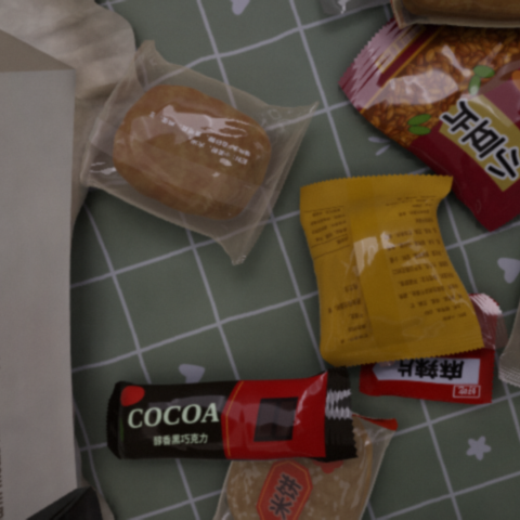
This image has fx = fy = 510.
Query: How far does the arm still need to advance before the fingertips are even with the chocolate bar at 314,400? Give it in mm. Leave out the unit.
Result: 154
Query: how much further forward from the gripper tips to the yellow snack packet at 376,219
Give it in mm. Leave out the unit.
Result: 179
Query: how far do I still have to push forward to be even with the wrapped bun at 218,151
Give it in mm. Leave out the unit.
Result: 179
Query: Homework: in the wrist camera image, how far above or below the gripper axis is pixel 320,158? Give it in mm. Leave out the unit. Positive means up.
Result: +36
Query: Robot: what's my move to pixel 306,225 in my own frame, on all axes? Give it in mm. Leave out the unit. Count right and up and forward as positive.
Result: (-9, +2, +202)
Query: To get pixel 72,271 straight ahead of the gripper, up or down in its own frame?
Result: down
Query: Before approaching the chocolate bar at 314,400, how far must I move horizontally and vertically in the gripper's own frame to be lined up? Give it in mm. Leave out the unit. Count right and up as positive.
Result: (-5, -79)
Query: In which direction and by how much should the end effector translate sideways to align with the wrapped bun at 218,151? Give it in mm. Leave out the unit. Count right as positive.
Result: -51
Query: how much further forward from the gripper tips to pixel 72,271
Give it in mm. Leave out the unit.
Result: 209
